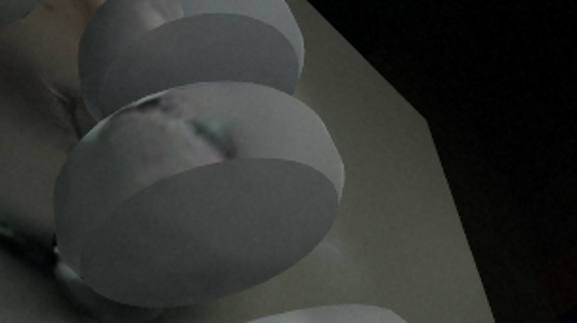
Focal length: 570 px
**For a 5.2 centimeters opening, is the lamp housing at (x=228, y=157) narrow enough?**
No.

